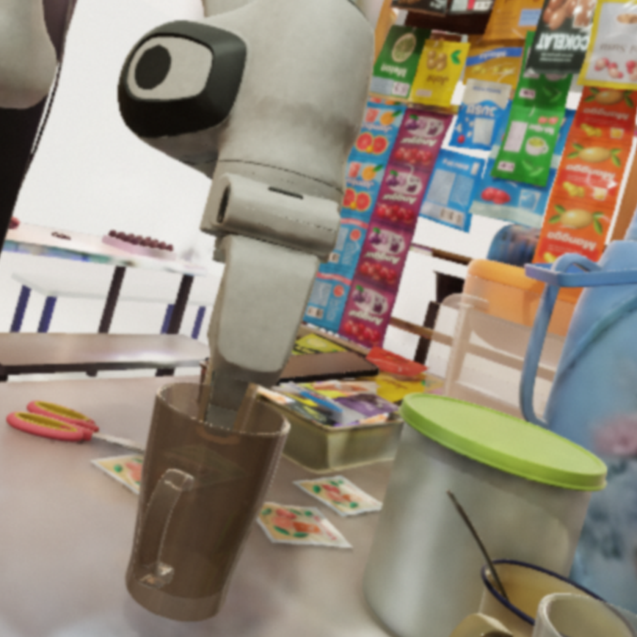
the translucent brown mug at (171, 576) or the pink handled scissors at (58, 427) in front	The translucent brown mug
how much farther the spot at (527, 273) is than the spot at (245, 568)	16.7 centimetres
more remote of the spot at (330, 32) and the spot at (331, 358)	The spot at (331, 358)
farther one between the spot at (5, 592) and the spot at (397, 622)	The spot at (397, 622)
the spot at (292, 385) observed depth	82.8 centimetres
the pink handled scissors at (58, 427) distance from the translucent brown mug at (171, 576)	29.7 centimetres
